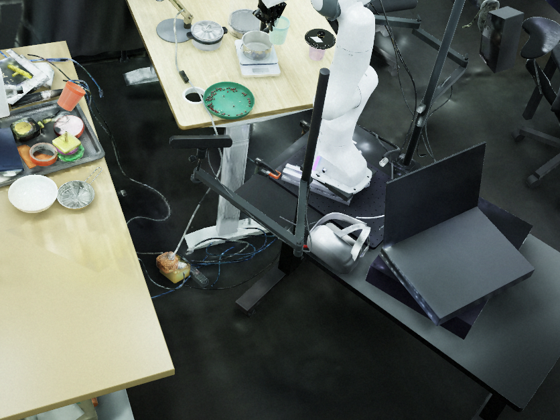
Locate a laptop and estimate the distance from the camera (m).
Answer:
[459, 274], 2.473 m

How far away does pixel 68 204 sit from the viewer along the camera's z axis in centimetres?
264.6

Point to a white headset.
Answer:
(340, 243)

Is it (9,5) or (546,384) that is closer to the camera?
(546,384)

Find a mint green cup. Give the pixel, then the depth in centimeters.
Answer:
(281, 24), 294.8 centimeters

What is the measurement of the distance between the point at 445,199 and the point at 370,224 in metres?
0.287

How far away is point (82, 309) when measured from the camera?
2.402 m

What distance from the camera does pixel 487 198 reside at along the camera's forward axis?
3884mm

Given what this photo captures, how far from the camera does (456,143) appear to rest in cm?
410.9

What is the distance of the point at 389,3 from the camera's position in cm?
403.3

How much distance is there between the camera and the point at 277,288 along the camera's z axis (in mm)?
3405

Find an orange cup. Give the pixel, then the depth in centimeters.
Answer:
[73, 98], 286.1 centimeters

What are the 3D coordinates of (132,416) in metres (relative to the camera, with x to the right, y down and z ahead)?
(-0.524, 0.735, 2.873)

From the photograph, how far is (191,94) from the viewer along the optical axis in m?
4.106

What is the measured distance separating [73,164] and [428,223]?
119.8cm

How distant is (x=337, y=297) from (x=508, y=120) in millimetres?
1540

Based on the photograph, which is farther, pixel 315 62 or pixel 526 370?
pixel 315 62

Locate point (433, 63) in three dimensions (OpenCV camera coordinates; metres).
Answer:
(0.853, -0.817, 4.502)

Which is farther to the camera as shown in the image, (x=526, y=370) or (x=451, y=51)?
(x=451, y=51)

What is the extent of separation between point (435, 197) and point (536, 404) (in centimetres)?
118.4

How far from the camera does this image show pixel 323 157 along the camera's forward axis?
8.822 ft
